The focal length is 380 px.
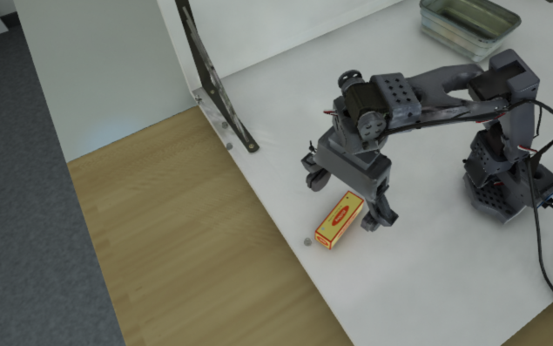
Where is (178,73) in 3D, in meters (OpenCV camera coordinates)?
(-0.198, -0.200, 0.767)

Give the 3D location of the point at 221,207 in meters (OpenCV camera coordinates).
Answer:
(-0.084, 0.054, 0.592)

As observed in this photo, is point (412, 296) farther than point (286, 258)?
No

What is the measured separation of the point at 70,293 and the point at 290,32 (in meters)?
1.138

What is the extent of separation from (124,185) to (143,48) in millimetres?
346

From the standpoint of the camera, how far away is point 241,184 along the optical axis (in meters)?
0.613

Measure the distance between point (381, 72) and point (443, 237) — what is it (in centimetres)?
33.7

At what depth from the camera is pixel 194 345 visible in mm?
487

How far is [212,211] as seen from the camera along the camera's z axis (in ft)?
1.935

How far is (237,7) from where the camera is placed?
63.0cm

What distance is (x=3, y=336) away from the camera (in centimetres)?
124.7

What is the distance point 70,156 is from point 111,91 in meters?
0.159

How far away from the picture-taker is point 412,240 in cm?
52.0

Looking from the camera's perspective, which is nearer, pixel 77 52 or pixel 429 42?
pixel 429 42

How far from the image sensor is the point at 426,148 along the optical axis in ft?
1.974

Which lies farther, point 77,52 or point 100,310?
point 100,310

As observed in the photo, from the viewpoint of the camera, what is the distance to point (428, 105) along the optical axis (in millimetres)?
335
